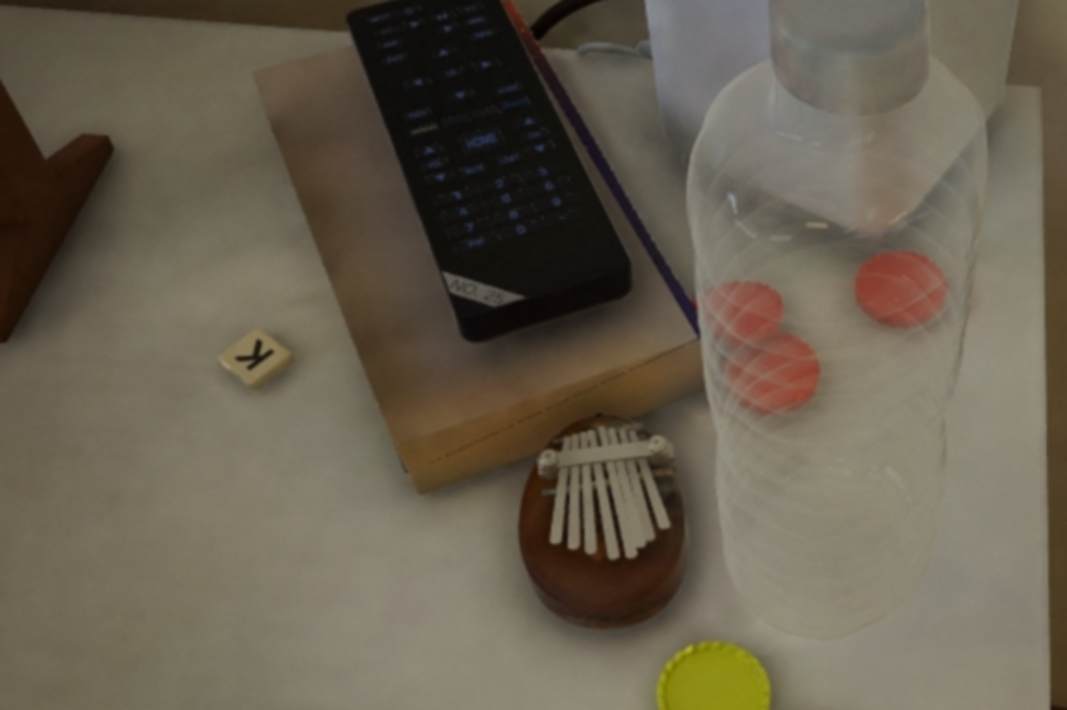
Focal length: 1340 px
<question>Tell me the width of the brown kalimba at 574,519 in the real world.
1: 5 centimeters
2: 10 centimeters</question>
<answer>1</answer>
<question>Compare the depth of the brown kalimba at 574,519 and the black remote at 459,114. Which is farther?
1: the brown kalimba
2: the black remote</question>
<answer>2</answer>
<question>Please tell me whether the clear bottle or the brown game rack is farther from the camera.
1: the brown game rack
2: the clear bottle</question>
<answer>1</answer>
